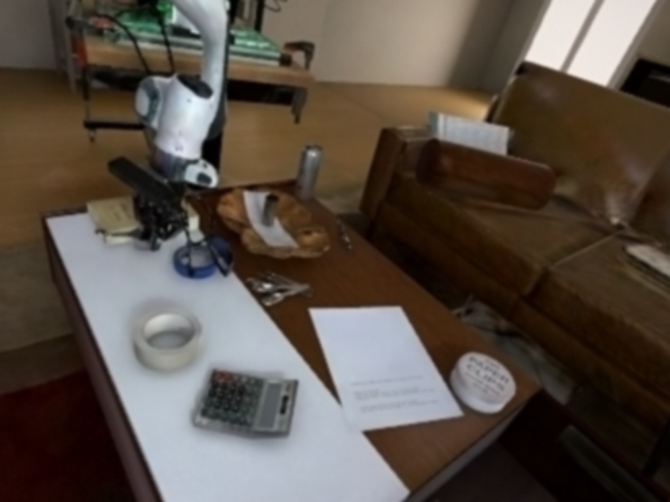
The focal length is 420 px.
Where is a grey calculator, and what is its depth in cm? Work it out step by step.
Location: (243, 418)
Edges: (200, 399), (293, 412)
Apparent size = sqrt((293 - 200)^2 + (412 - 399)^2) = 94 px
Actual size ≈ 14.2 cm
Depth = focal length * actual size / apparent size = 420 * 14.2 / 94 = 63.4 cm
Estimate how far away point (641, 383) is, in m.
1.128
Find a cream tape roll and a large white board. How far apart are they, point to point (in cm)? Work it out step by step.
Cream tape roll: at (178, 362), depth ≈ 68.0 cm
Large white board: at (304, 481), depth ≈ 59.1 cm
Gap in the image plane ≈ 25.0 cm
Depth gap = 68.0 - 59.1 = 8.9 cm
Straight-line distance = sqrt(gap in the image plane^2 + depth gap^2) = sqrt(25.0^2 + 8.9^2) = 26.5 cm
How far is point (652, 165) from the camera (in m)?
1.475
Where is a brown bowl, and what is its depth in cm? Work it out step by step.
Location: (318, 238)
Edges: (224, 222), (319, 222)
Apparent size = 319 - 224 = 95 px
Actual size ≈ 23.9 cm
Depth = focal length * actual size / apparent size = 420 * 23.9 / 95 = 105.7 cm
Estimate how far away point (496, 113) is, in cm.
183.7
